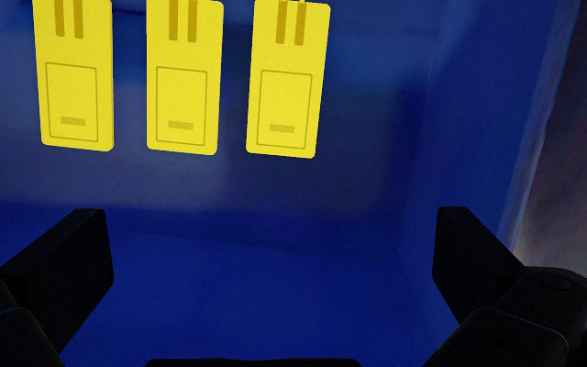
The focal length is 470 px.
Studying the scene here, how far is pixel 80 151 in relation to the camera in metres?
0.48

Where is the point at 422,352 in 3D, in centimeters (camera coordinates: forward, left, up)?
(36.9, -10.0, -13.2)

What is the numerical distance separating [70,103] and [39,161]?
3.24 inches

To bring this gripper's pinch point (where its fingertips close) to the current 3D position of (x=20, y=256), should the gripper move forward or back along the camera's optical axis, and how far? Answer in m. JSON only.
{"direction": "back", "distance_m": 0.045}

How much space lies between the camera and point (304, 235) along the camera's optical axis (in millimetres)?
508

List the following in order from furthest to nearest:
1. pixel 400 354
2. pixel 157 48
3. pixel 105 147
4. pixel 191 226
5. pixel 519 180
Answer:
pixel 191 226, pixel 105 147, pixel 157 48, pixel 400 354, pixel 519 180

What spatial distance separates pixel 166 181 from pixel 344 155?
0.19 meters

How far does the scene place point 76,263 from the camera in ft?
0.35

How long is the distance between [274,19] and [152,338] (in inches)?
11.21

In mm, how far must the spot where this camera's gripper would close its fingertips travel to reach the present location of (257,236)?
375

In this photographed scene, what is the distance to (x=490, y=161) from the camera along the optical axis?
0.30m

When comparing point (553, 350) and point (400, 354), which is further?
point (400, 354)

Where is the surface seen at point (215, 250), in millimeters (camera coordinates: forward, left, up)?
(494, 82, -70)

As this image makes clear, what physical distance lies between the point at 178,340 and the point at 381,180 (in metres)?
0.25

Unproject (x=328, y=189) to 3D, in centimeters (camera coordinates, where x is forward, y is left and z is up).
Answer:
(49.0, -3.7, -0.6)

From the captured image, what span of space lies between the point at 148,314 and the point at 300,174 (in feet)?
0.65

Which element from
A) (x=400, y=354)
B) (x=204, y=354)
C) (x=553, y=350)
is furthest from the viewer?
(x=400, y=354)

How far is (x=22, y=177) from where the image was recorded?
1.623 feet

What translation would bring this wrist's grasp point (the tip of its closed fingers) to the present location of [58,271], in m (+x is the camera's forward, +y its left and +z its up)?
(-0.040, 0.043, -0.005)

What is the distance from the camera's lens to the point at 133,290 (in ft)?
1.35

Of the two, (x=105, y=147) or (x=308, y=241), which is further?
(x=308, y=241)

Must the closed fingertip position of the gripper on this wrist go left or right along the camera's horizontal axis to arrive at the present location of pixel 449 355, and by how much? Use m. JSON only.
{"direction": "right", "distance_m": 0.024}

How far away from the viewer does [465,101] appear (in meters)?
0.35

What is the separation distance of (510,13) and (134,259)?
37.9 cm

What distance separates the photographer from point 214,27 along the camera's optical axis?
0.42 meters

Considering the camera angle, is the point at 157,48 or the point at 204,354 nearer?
the point at 204,354

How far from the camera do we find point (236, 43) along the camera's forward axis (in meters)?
0.45
